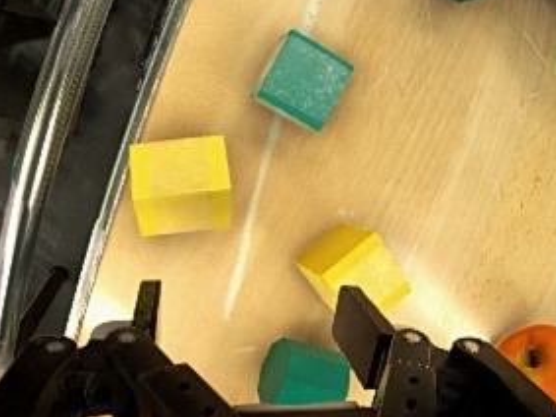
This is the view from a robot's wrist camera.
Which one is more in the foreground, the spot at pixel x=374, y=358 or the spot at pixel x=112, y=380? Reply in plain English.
Between the spot at pixel x=374, y=358 and the spot at pixel x=112, y=380, the one closer to the camera is the spot at pixel x=112, y=380.

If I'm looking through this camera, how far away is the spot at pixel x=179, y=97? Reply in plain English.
The camera sees the spot at pixel x=179, y=97 at a depth of 20.0 centimetres.

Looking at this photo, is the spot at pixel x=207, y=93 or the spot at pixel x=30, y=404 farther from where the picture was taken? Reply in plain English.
Comparing the spot at pixel x=30, y=404 and the spot at pixel x=207, y=93, the more distant object is the spot at pixel x=207, y=93.

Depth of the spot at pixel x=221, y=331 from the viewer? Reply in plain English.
From the look of it, the spot at pixel x=221, y=331 is 23.1 centimetres from the camera.

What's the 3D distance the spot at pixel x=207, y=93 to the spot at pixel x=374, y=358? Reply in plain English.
A straight line from the spot at pixel x=207, y=93 to the spot at pixel x=374, y=358 would be 13.8 centimetres long.

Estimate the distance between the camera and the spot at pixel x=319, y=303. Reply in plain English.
The range from the camera to the spot at pixel x=319, y=303 is 24.0 centimetres.

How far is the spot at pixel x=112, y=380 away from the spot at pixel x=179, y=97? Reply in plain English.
Straight-line distance, the spot at pixel x=112, y=380 to the spot at pixel x=179, y=97: 14.0 centimetres.

